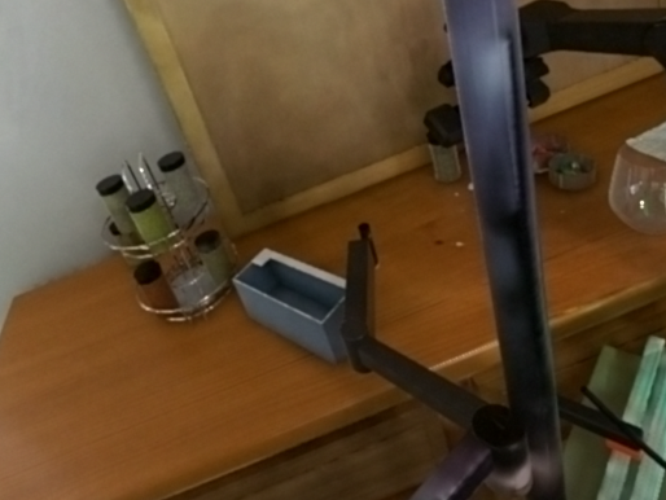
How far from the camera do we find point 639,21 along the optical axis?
0.50m

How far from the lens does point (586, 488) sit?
653 millimetres

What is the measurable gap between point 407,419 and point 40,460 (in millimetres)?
483

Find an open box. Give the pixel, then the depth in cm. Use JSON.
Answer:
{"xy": [263, 285], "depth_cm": 79.4}

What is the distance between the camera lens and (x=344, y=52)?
2.690 feet

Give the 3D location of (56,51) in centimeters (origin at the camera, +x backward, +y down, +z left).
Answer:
(-75.8, -34.8, 48.2)

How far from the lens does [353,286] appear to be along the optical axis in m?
0.58

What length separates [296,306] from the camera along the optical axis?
2.566 feet

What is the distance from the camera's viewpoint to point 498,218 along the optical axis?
30.4cm

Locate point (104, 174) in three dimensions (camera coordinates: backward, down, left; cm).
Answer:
(-91.5, -15.7, 45.2)

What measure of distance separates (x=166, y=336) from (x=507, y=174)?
2.124 feet

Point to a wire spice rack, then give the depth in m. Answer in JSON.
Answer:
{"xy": [202, 289], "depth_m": 0.852}

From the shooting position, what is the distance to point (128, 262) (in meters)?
0.95

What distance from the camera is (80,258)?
3.287 feet
